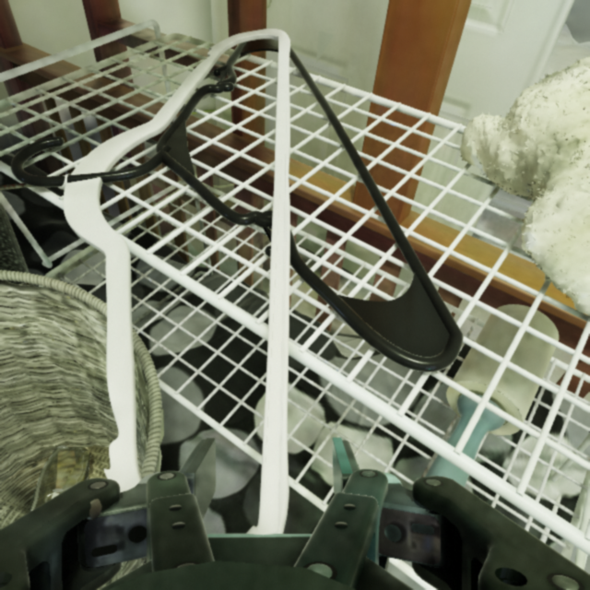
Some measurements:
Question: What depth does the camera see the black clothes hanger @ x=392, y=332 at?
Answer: 21.9cm.

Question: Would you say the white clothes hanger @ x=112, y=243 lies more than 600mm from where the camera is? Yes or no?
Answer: No.

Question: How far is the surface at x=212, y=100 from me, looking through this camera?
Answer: 179.1cm.

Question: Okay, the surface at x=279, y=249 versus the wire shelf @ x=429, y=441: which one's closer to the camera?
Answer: The wire shelf @ x=429, y=441.

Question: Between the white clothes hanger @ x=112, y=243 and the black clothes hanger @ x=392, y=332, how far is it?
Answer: 15.9cm.

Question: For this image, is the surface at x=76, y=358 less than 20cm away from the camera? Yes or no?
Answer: No.

